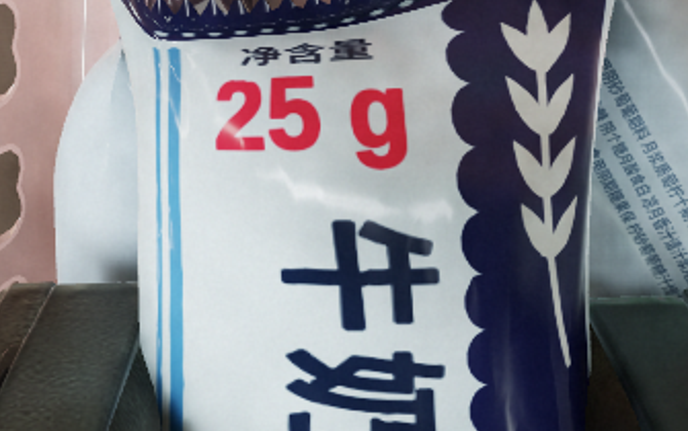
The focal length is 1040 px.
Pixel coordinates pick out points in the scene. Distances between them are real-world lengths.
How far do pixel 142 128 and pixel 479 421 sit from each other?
0.133 feet

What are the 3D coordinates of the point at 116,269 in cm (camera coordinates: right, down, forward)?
(-2.8, 0.7, 12.6)

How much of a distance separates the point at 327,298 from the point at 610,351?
28mm

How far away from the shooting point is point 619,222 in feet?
0.367

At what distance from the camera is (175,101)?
93 millimetres

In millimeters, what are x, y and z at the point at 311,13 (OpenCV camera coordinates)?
(-3, -18, 91)

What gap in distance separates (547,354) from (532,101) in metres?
0.023

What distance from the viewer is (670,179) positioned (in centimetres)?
10.7

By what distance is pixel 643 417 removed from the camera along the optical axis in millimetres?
87

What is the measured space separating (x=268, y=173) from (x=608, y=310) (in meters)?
0.039

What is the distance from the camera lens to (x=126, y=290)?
105mm

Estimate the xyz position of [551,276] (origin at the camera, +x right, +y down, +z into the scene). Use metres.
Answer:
(0.018, 0.005, 0.092)

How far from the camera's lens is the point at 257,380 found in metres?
0.094

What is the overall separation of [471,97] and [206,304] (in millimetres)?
30

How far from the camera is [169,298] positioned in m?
0.095

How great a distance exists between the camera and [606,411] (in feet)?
0.307

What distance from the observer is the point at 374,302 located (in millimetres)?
91
